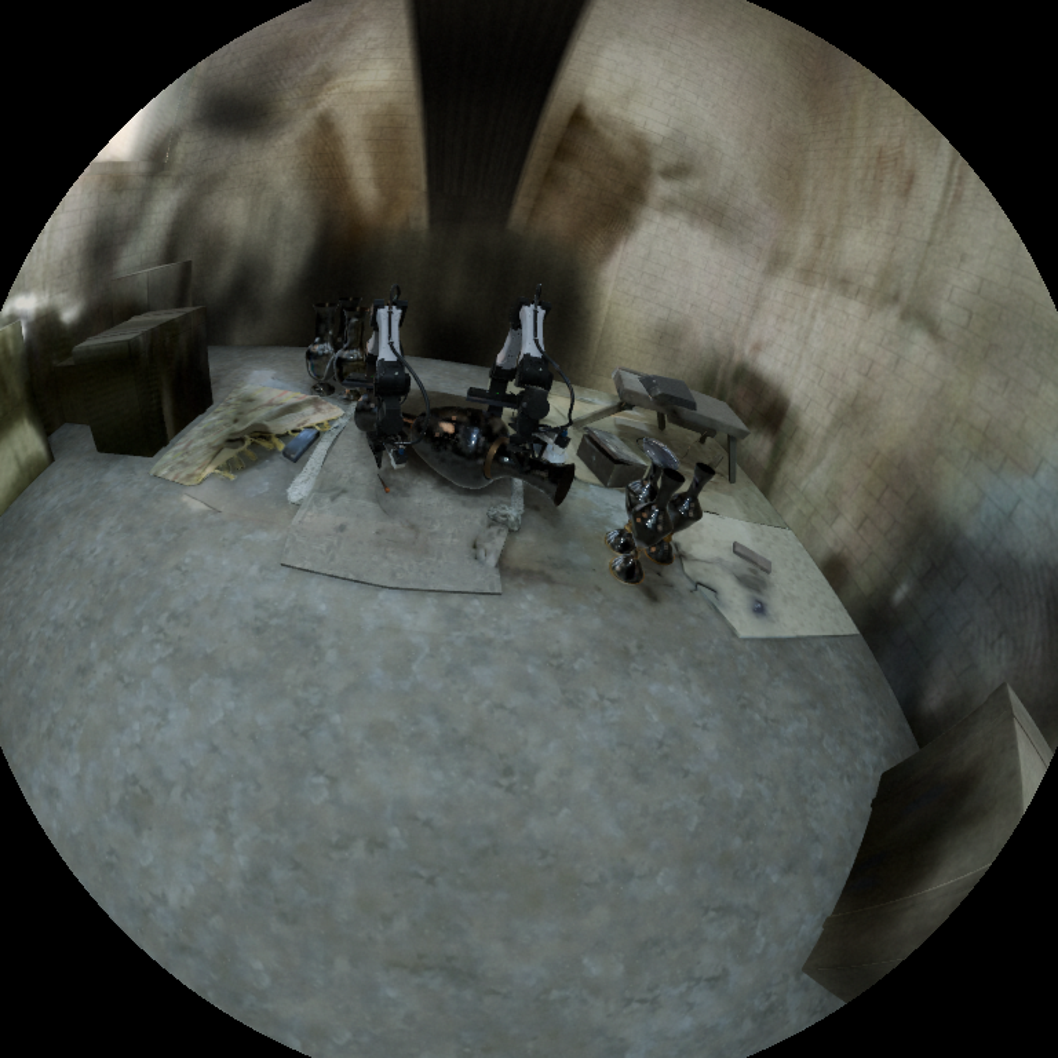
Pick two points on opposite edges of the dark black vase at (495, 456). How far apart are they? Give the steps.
Actual span ≈ 18.6 cm
Endpoints: (480, 487), (509, 429)
Span in the image = sqrt((509 - 480)^2 + (487 - 429)^2) = 65 px
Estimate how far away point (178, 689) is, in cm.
48.2
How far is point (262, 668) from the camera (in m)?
0.59
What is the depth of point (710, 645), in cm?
90.4
